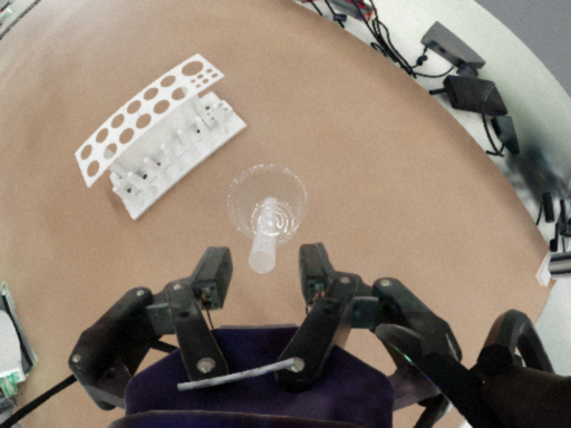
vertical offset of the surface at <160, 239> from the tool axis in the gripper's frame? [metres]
Go 0.048 m down.

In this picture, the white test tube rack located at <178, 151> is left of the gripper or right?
I'm going with left.

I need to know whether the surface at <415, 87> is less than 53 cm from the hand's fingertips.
Yes

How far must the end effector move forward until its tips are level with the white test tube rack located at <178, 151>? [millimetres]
That'd be 218 mm.

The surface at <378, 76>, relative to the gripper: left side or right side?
Confirmed: right.

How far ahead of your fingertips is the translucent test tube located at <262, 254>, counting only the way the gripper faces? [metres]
0.021 m in the pointing direction.

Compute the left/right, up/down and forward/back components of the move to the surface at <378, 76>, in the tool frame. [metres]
It's 0.195 m to the right, 0.213 m up and 0.284 m forward.

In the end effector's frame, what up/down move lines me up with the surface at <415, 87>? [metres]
It's 0.197 m up in the gripper's frame.

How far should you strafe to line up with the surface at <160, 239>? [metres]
Maybe 0.160 m to the left.

